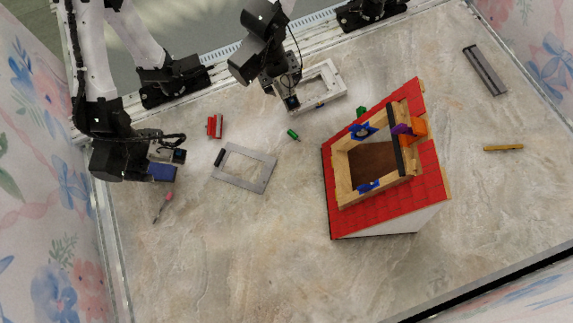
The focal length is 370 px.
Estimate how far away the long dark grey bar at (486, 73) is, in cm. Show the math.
Real span ≈ 15.7 cm
Opposite edges: (467, 46), (501, 94)
Apparent span = sqrt((501 - 467)^2 + (94 - 46)^2) = 59 px
Depth = focal length * real span / apparent span = 370 * 15.7 / 59 = 98.5 cm
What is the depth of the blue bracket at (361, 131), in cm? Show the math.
Real span ≈ 5.1 cm
Opposite edges: (350, 131), (375, 131)
Apparent span = 375 - 350 = 25 px
Depth = focal length * real span / apparent span = 370 * 5.1 / 25 = 75.5 cm
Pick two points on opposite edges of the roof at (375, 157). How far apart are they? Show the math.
Real span ≈ 29.0 cm
Opposite edges: (363, 106), (395, 234)
Apparent span = sqrt((395 - 363)^2 + (234 - 106)^2) = 132 px
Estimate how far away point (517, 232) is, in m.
0.809
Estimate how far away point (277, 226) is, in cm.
86.9
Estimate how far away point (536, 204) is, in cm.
82.9
